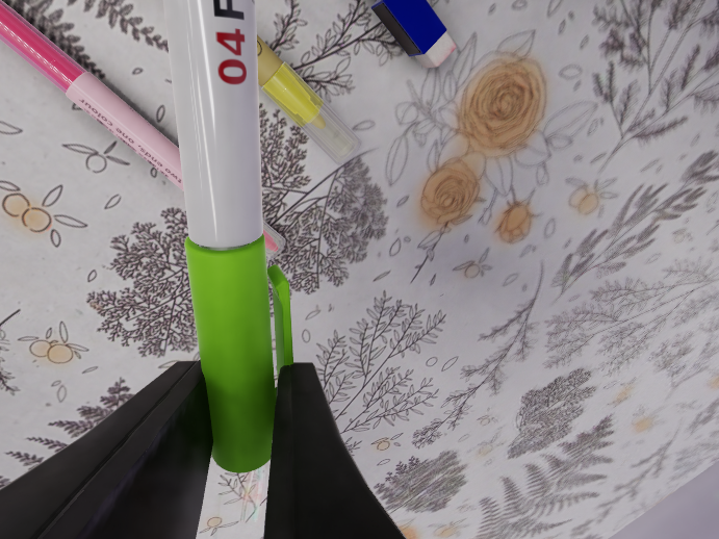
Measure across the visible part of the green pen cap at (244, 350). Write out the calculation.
Actual size ≈ 1.4 cm
Opposite edges: (199, 356), (292, 344)
Size in the image = √((292 - 199)² + (356 - 344)²) = 94 px
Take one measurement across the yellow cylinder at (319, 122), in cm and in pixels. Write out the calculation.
Actual size ≈ 3.9 cm
Opposite edges: (273, 76), (353, 156)
Size in the image = √((353 - 273)² + (156 - 76)²) = 113 px
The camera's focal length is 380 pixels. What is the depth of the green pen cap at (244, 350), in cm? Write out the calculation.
Depth = focal length × actual size / size in the image = 380 × 1.4 / 94 = 5.7 cm
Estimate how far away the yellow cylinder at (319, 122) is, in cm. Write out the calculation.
Depth = focal length × actual size / size in the image = 380 × 3.9 / 113 = 13.1 cm
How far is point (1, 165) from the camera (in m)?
0.131
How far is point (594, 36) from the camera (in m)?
0.152
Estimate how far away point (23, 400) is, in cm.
16.7
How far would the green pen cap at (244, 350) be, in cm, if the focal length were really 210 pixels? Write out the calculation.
Depth = focal length × actual size / size in the image = 210 × 1.4 / 94 = 3.1 cm
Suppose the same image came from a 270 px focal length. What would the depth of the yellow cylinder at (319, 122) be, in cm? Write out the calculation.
Depth = focal length × actual size / size in the image = 270 × 3.9 / 113 = 9.3 cm
